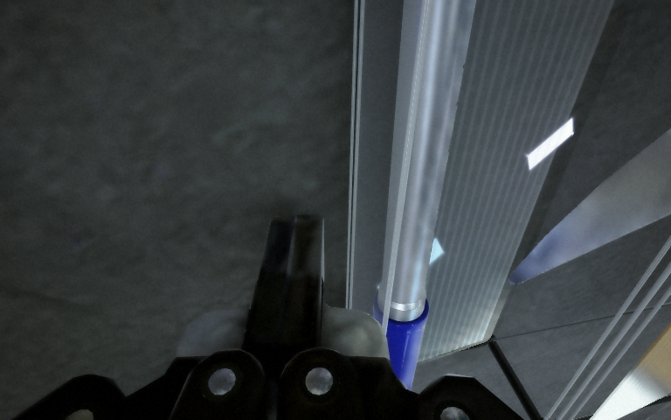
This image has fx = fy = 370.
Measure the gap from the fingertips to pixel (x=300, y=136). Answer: 0.030 m
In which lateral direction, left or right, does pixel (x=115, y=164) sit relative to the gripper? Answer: left
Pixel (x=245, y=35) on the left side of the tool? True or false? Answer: true
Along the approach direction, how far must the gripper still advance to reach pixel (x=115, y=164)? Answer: 0.008 m
